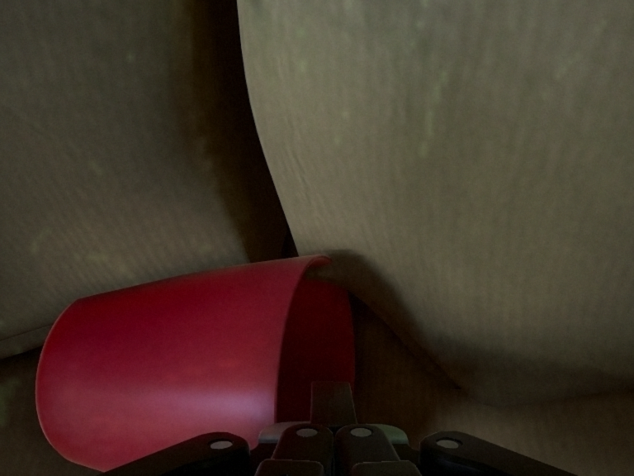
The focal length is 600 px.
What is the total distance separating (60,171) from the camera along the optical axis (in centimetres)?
17.7

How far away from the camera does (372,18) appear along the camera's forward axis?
0.132 m

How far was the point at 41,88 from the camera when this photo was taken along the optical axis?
159 mm

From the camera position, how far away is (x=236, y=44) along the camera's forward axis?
0.732ft

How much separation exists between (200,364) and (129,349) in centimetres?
2.7

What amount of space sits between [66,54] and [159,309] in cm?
7.7

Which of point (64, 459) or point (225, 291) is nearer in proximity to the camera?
point (225, 291)

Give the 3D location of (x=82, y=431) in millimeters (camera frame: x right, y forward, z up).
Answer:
(-72, 185, -60)

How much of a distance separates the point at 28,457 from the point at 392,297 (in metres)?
0.146

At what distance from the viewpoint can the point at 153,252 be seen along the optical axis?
0.198 metres

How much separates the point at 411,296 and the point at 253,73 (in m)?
0.084

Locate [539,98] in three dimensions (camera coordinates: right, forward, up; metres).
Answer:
(0.046, 0.125, 0.029)

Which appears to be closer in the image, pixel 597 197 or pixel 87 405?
pixel 597 197

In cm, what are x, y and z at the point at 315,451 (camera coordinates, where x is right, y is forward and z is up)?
(0.0, 12.4, -4.4)

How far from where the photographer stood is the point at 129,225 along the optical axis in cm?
19.3

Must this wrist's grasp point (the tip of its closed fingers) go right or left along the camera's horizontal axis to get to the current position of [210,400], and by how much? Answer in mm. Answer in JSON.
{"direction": "left", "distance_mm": 33}

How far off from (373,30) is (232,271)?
0.090m

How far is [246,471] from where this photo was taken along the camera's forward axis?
126 mm

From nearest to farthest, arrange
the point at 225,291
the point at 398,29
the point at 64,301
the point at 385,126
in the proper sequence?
the point at 398,29
the point at 385,126
the point at 225,291
the point at 64,301

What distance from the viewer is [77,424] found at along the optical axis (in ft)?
0.606

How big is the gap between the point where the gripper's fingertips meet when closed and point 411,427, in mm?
51

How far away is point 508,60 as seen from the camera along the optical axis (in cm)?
12.2

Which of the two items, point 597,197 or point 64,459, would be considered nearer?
point 597,197

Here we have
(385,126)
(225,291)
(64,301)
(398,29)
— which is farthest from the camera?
(64,301)

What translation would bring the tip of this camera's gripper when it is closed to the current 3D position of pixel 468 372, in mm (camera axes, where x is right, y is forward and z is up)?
(46, 17, 10)

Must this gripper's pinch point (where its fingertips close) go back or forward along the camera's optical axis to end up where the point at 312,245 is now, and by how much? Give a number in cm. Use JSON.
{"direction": "forward", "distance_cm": 2.5}

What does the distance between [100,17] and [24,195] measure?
61 mm
